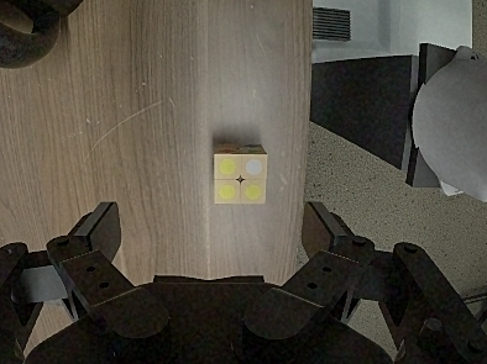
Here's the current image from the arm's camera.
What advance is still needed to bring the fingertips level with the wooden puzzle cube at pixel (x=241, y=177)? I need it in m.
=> ~0.153 metres.
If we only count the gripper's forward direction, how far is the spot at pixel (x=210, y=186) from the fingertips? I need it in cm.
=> ~20.2 centimetres.
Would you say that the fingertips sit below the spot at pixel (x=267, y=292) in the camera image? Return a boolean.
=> False.
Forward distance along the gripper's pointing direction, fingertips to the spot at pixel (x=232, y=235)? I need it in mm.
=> ~202 millimetres.
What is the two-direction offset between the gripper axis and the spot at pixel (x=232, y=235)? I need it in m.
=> Right by 0.022 metres, down by 0.114 metres.
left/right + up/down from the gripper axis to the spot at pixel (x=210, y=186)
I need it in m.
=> Left by 0.003 metres, down by 0.055 metres.
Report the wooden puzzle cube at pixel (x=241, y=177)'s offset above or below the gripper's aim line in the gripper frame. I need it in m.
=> Down by 0.028 metres.
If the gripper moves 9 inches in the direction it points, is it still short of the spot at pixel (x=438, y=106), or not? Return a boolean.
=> False
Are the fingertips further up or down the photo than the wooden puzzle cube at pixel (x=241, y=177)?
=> Down.
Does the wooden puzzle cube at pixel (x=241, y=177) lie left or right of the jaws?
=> Right.
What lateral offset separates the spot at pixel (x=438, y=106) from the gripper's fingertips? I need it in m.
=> Right by 0.234 metres.
